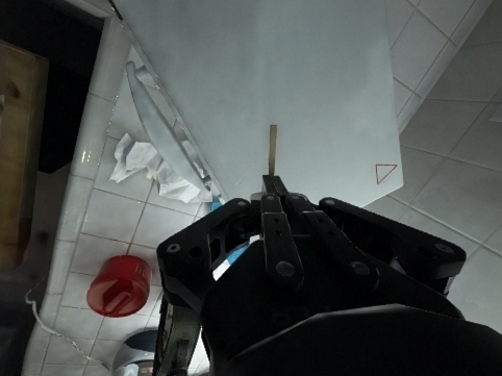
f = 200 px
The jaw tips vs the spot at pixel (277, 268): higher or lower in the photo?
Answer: The jaw tips are higher in the photo.
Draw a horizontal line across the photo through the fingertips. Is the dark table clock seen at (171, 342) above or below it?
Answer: In the photo, the dark table clock seen at (171, 342) is below the fingertips.
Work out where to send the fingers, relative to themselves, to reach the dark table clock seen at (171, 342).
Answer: Should be 5.0 inches left, 11.9 inches down and 2.0 inches forward.
